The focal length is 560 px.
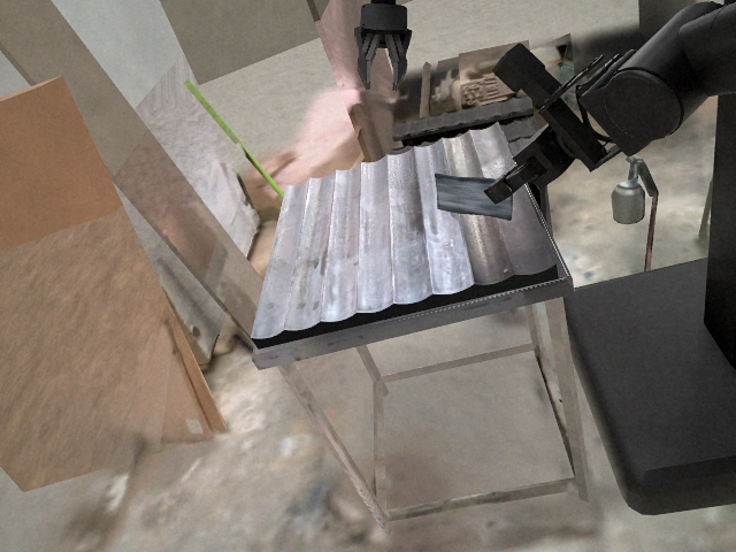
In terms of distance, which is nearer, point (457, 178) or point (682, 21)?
point (682, 21)

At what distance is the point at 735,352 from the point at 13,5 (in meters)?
1.796

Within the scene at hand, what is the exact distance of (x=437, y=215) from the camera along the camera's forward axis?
39.55 inches

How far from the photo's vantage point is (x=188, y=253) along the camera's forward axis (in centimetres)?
171.4

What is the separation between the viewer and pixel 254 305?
201.1cm

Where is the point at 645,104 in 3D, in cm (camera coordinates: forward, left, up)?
(51.3, -25.4, 15.7)

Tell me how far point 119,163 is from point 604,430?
4.539 ft

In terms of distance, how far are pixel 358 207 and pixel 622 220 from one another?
1.190m

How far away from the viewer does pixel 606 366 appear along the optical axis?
1.253 metres

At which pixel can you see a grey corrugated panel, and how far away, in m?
(362, 258), 0.973 m

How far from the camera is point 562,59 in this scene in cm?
228.1

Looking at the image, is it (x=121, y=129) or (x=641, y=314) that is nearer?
(x=641, y=314)

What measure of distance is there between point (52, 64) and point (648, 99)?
1.435 m

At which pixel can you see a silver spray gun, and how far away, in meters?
(629, 192), 1.839 meters

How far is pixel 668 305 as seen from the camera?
4.335 ft

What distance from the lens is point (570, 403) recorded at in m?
1.043

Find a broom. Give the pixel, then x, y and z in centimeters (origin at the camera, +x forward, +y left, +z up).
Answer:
(261, 171), at (230.0, 43.6, 42.7)

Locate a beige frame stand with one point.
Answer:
[559,398]

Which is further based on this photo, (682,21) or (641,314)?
(641,314)

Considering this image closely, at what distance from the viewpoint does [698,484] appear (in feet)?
3.383

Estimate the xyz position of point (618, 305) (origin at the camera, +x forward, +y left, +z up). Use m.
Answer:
(1.370, -0.611, -0.072)
